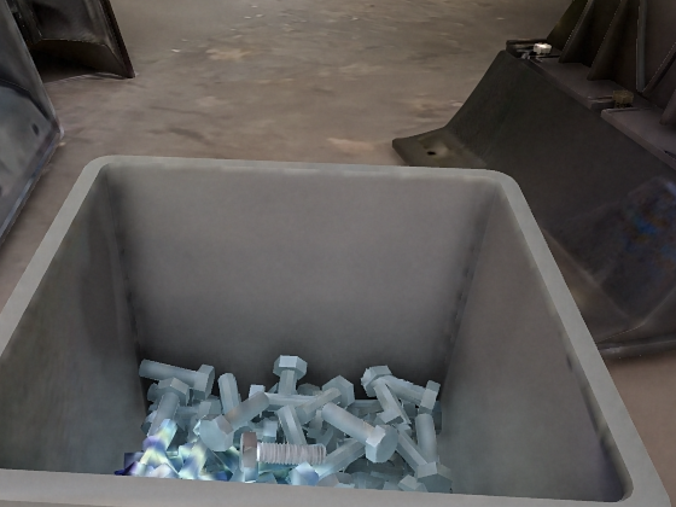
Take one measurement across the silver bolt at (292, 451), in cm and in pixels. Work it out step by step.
Real size: about 2.4 cm
Opposite edges: (239, 451), (325, 451)
Size in pixels = 325 - 239 = 86 px
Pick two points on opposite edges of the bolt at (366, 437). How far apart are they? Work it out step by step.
Real size: about 2.3 cm
Opposite edges: (324, 421), (395, 449)
Size in pixels = sqrt((395 - 324)^2 + (449 - 421)^2) = 76 px
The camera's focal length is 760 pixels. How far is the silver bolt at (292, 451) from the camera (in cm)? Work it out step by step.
Depth = focal length * real size / size in pixels = 760 * 2.4 / 86 = 21.2 cm
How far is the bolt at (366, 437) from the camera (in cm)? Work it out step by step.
Depth = focal length * real size / size in pixels = 760 * 2.3 / 76 = 23.0 cm
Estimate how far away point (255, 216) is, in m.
0.232
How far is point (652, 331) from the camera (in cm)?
34.8
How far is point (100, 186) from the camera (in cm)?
22.0
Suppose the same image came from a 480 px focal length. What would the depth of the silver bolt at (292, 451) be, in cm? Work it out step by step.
Depth = focal length * real size / size in pixels = 480 * 2.4 / 86 = 13.4 cm
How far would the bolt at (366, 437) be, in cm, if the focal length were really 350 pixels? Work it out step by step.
Depth = focal length * real size / size in pixels = 350 * 2.3 / 76 = 10.6 cm
